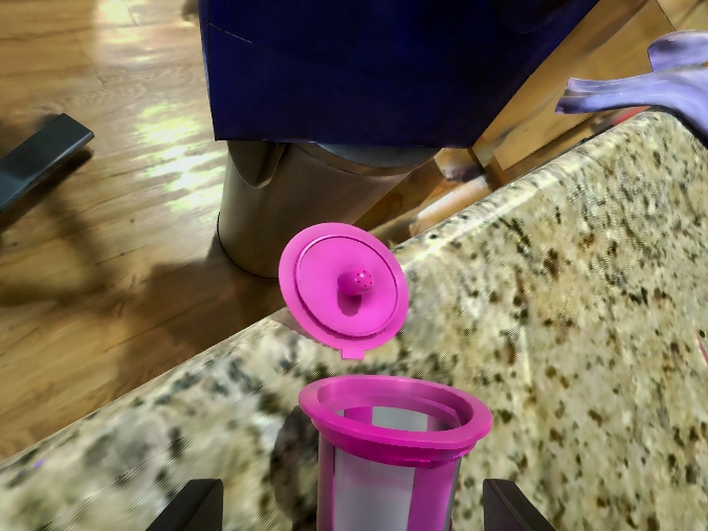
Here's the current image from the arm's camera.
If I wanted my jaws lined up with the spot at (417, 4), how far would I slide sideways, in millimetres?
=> 45 mm right
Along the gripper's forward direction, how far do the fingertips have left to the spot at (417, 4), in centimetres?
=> Around 11.6 cm
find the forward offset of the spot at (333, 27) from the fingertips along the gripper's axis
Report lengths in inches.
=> Around 5.0 in
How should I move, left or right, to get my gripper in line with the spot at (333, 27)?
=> Left
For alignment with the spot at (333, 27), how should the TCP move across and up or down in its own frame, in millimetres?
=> 13 mm left / 248 mm up
